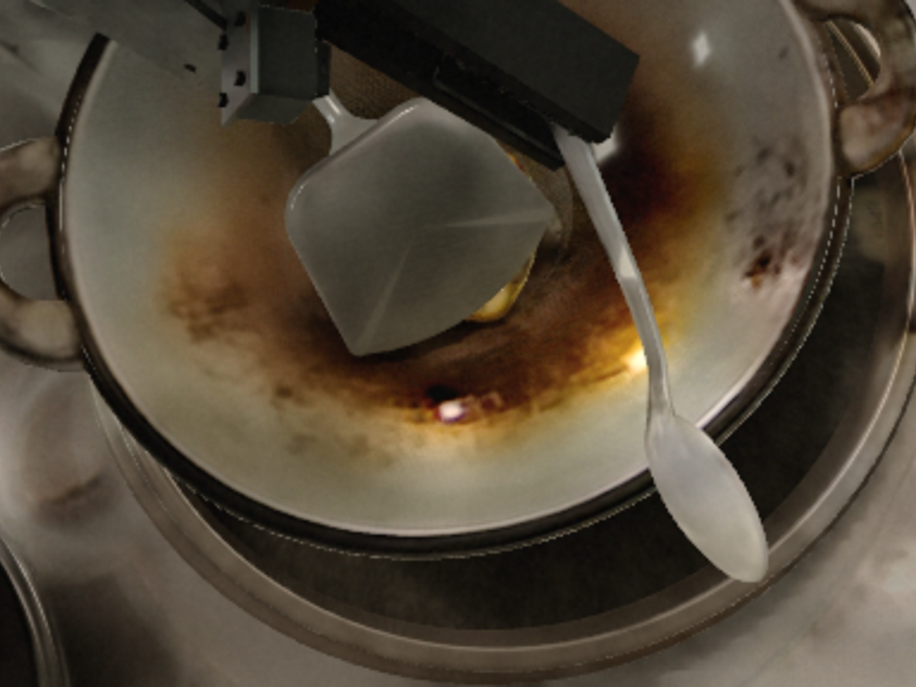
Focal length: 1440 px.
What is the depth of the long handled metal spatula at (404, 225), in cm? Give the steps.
True size ≈ 9.9 cm
Edges: (331, 144), (479, 308)
Apparent size = √((479 − 331)² + (308 − 144)²) = 221 px
Distance = focal length × true size / apparent size = 1440 × 9.9 / 221 = 64.5 cm
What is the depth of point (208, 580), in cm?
67.6
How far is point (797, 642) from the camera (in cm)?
63.9
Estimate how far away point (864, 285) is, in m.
0.675
